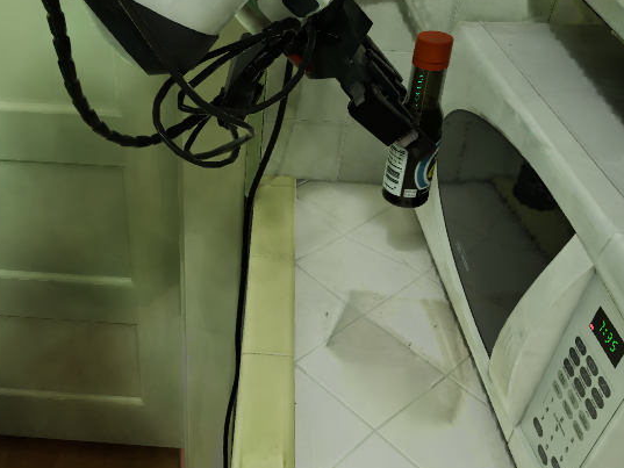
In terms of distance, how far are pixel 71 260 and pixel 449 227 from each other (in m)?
0.764

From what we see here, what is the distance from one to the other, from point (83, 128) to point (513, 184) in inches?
27.52

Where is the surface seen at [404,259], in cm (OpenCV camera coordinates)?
(11.1, 3.2, 84.3)

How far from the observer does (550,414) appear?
1.802 feet

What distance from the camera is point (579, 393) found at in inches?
20.05

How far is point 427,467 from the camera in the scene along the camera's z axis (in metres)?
0.616

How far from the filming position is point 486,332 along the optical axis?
0.669 meters

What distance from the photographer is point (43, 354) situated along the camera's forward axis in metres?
1.389

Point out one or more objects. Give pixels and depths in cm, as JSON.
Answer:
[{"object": "black cord", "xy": [226, 440], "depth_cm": 125.2}, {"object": "dark sauce bottle", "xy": [427, 98], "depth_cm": 61.5}]

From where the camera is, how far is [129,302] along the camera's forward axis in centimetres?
128.2

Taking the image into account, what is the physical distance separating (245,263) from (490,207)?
0.424 metres

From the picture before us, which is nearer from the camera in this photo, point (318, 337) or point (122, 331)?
point (318, 337)

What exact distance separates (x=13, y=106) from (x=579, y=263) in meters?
0.867

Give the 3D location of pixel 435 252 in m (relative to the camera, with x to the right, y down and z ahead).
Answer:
(0.140, 0.022, 0.800)

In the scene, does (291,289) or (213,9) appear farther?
(291,289)

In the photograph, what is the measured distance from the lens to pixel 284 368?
676mm

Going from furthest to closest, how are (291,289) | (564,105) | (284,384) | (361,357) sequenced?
(291,289)
(361,357)
(284,384)
(564,105)

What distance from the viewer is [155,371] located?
1412 millimetres
